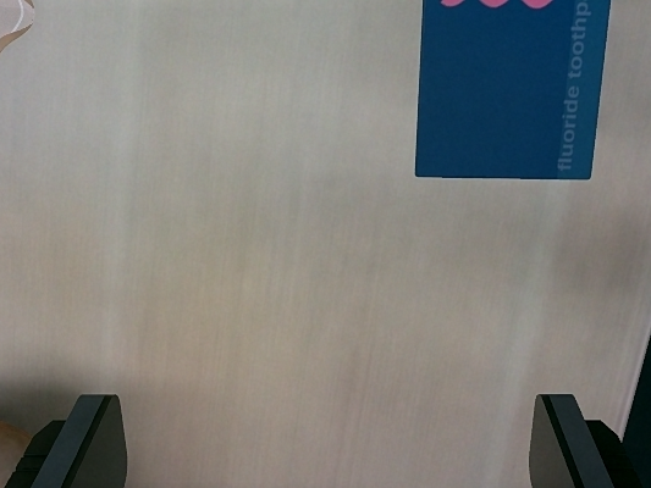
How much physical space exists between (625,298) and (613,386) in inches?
1.73

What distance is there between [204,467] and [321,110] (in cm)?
18.2

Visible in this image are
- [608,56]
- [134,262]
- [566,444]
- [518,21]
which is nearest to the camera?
[566,444]

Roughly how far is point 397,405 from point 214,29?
19.0cm

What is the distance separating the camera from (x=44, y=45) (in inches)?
13.50

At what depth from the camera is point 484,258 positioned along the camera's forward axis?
36.4cm

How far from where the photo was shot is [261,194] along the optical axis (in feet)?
1.176

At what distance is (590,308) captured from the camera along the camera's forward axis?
369 millimetres

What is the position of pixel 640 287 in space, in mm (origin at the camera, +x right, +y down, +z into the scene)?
(143, 20, 366)

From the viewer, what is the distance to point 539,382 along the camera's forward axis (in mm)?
380

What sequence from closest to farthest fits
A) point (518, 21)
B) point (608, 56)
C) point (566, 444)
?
point (566, 444) → point (518, 21) → point (608, 56)

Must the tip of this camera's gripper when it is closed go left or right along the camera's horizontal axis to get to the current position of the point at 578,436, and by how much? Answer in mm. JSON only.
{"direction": "right", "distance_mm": 46}

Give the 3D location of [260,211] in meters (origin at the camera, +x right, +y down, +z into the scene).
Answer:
(-0.028, -0.014, 0.361)

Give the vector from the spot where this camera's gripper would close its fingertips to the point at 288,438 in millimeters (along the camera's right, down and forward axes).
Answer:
(-18, 57, 217)

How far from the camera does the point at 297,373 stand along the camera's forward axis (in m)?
0.382

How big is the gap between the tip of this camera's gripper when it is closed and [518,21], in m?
0.121

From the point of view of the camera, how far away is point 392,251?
0.364 m

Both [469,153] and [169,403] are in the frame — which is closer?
[469,153]

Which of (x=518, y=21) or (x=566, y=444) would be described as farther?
(x=518, y=21)

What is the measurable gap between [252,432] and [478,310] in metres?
0.122

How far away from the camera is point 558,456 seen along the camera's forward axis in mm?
147

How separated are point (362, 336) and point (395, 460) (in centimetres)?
6.7

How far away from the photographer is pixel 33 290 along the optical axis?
0.374 meters

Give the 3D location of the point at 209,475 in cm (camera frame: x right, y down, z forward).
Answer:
(-5.6, 11.3, 39.9)

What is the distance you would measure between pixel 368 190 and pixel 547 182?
0.078 m

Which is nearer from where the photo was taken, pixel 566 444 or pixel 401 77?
pixel 566 444

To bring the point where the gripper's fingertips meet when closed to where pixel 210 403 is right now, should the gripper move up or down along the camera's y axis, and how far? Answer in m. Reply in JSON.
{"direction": "down", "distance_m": 0.039}
